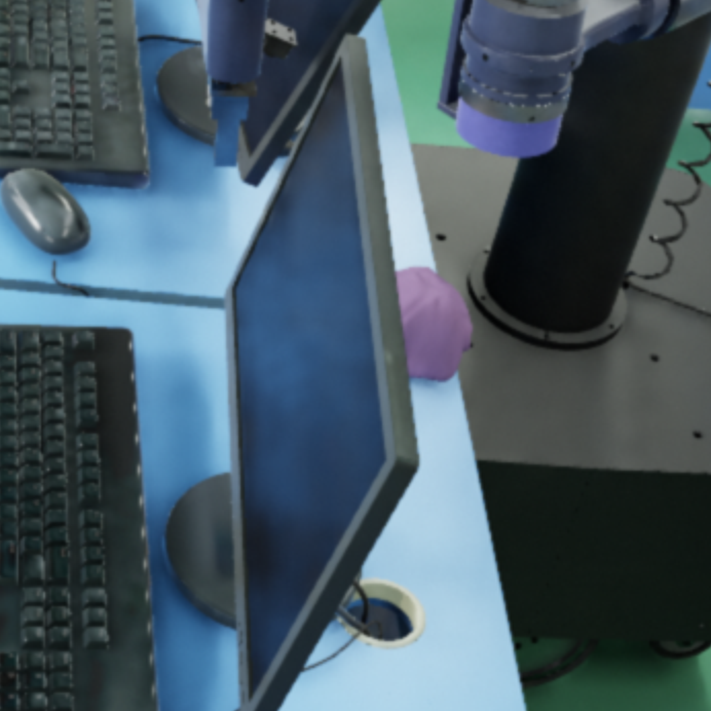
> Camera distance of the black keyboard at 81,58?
2.15 m
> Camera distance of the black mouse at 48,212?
1.95 m
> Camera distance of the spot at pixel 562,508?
2.46 m
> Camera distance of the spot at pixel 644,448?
2.47 m
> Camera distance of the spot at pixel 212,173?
2.10 m
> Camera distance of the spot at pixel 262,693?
1.49 m
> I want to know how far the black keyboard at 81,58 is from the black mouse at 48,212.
0.26 m
